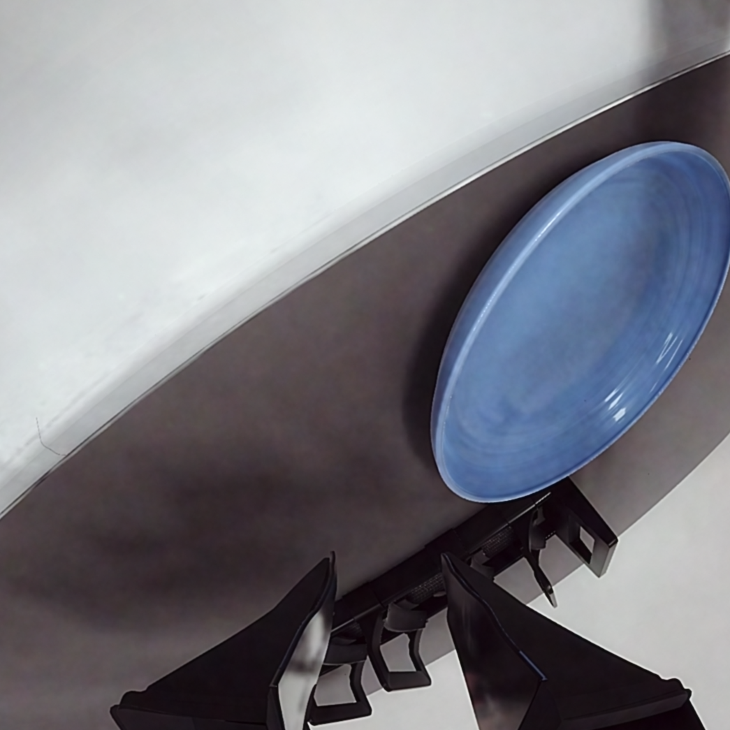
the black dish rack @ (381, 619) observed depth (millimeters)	292
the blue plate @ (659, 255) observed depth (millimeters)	202
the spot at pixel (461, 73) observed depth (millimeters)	110
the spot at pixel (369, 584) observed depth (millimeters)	298
